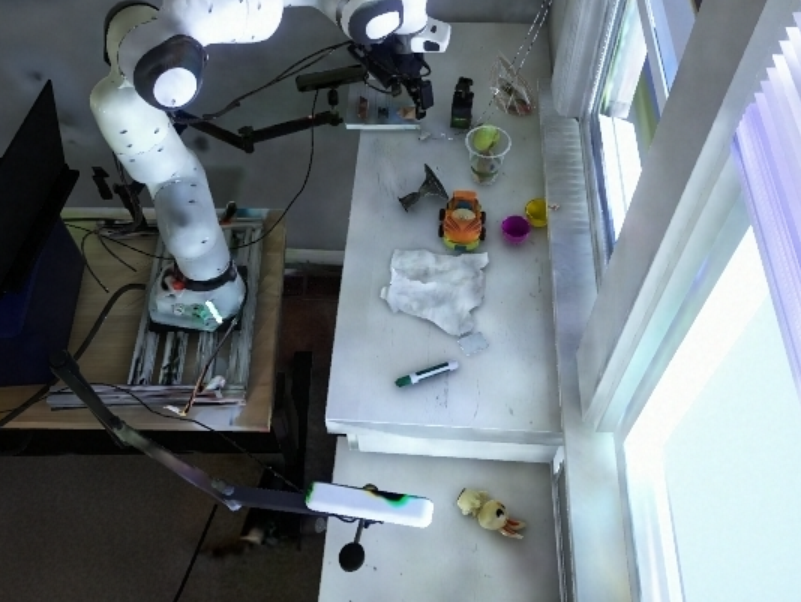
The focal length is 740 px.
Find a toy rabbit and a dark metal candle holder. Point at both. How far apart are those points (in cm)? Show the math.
Toy rabbit: pixel (494, 520), depth ≈ 137.6 cm
Dark metal candle holder: pixel (408, 200), depth ≈ 157.7 cm
Difference in the image plane ≈ 63.4 cm
Depth difference = 157.7 − 137.6 = 20.1 cm
Total distance = √(difference in the image plane² + depth difference²) = √(63.4² + 20.1²) = 66.5 cm
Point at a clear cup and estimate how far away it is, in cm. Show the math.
Location: (491, 164)
Edge pixels: (472, 176), (495, 126)
Size in the image = √((495 − 472)² + (176 − 126)²) = 55 px
Real size ≈ 11.7 cm
Distance from the camera = focal length × real size / size in the image = 740 × 11.7 / 55 = 157.4 cm
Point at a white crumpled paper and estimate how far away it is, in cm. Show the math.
Location: (419, 278)
Edge pixels: (387, 285), (484, 295)
Size in the image = √((484 − 387)² + (295 − 285)²) = 98 px
Real size ≈ 19.5 cm
Distance from the camera = focal length × real size / size in the image = 740 × 19.5 / 98 = 147.2 cm
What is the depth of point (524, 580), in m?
1.36
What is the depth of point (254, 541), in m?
2.27
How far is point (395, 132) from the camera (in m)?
1.75
